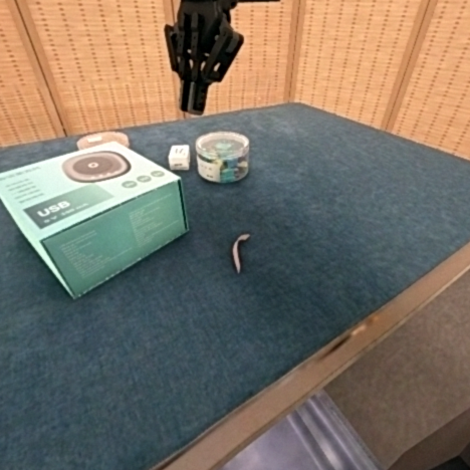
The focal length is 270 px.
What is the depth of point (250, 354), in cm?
26.1
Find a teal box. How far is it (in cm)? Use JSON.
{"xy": [51, 205], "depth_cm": 29.0}
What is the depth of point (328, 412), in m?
0.504
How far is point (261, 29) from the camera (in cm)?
114.4
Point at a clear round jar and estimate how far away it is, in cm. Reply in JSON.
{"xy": [206, 168], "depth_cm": 50.5}
